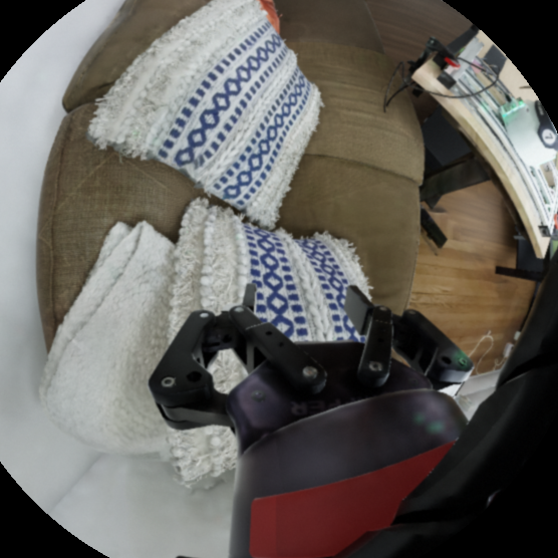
Find the distance between the spot at (223, 495) and the spot at (194, 157). Give it in mm. Answer in JSON.

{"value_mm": 949}

Find the distance between the spot at (416, 172) and the spot at (346, 50). Give it in mm. Answer in JSON.

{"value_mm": 522}

distance camera the spot at (223, 495)
Give it in mm. Answer in JSON.

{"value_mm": 478}

Depth to the spot at (416, 172), please. Give it in mm. Answer in JSON.

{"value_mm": 558}

From where the camera is, is the spot at (60, 380) the more distant one compared to the spot at (249, 93)? Answer in JSON.

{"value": false}

i need the depth for the spot at (346, 50)
Give it in mm. Answer in JSON.

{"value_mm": 478}

